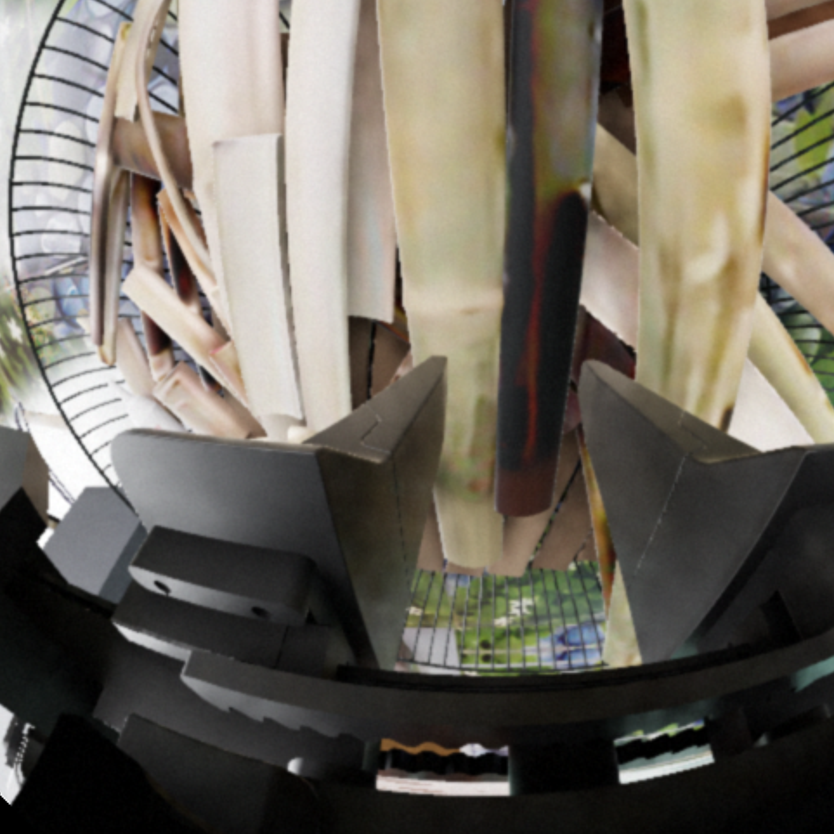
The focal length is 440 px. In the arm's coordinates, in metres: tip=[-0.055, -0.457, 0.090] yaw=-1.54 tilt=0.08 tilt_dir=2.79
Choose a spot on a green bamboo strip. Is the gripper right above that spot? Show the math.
Green bamboo strip: pixel (675, 23)
Going straight down, the gripper lands at: (509, 313)
Offset right in the image ≈ 0.035 m
Offset up in the image ≈ 0.094 m
Image right, in the arm's axes = (cos(yaw), sin(yaw)) = (cos(-1.54), sin(-1.54)) = (0.031, -1.000)
Image up, in the arm's axes = (-sin(yaw), cos(yaw)) = (1.000, 0.031)
Move = offset right × image right + offset up × image up = 0.035 × (0.031, -1.000) + 0.094 × (1.000, 0.031) = (0.095, -0.032) m
New position = tip + move = (-0.055, -0.457) + (0.095, -0.032) = (0.040, -0.489) m
Distance to move = √(0.095² + (-0.032)²) = 0.100 m
Lined up (within 0.02 m)? 0.100 ≥ 0.02, so no
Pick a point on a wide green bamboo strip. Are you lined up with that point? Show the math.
Wide green bamboo strip: pixel (451, 78)
Going straight down, the gripper lands at: (509, 313)
Offset right in the image ≈ -0.020 m
Offset up in the image ≈ 0.074 m
Image right, in the arm's axes = (cos(yaw), sin(yaw)) = (cos(-1.54), sin(-1.54)) = (0.031, -1.000)
Image up, in the arm's axes = (-sin(yaw), cos(yaw)) = (1.000, 0.031)
Move = offset right × image right + offset up × image up = -0.020 × (0.031, -1.000) + 0.074 × (1.000, 0.031) = (0.073, 0.022) m
New position = tip + move = (-0.055, -0.457) + (0.073, 0.022) = (0.018, -0.435) m
Distance to move = √(0.073² + 0.022²) = 0.076 m
Lined up (within 0.02 m)? 0.076 ≥ 0.02, so no
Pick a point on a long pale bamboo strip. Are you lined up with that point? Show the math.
Long pale bamboo strip: pixel (307, 156)
Going straight down, the gripper lands at: (509, 313)
Offset right in the image ≈ -0.062 m
Offset up in the image ≈ 0.052 m
Image right, in the arm's axes = (cos(yaw), sin(yaw)) = (cos(-1.54), sin(-1.54)) = (0.031, -1.000)
Image up, in the arm's axes = (-sin(yaw), cos(yaw)) = (1.000, 0.031)
Move = offset right × image right + offset up × image up = -0.062 × (0.031, -1.000) + 0.052 × (1.000, 0.031) = (0.050, 0.064) m
New position = tip + move = (-0.055, -0.457) + (0.050, 0.064) = (-0.005, -0.393) m
Distance to move = √(0.050² + 0.064²) = 0.081 m
Lined up (within 0.02 m)? 0.081 ≥ 0.02, so no
